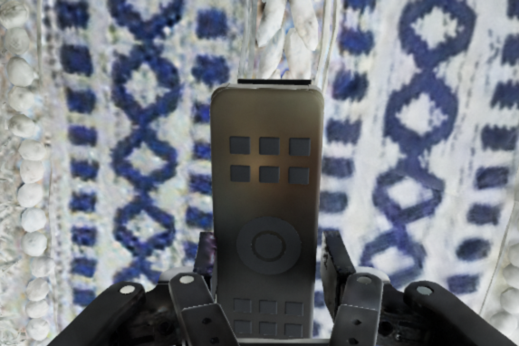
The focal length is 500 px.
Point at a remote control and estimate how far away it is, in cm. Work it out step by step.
Pixel: (276, 150)
Edge pixels: (212, 209), (318, 209)
Span in pixels = 318 - 212 = 106 px
Physical span: about 4.1 cm
Distance = focal length * physical span / span in pixels = 500 * 4.1 / 106 = 19.3 cm
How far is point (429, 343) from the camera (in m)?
0.164
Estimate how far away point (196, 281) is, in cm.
16.5
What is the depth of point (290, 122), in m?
0.179
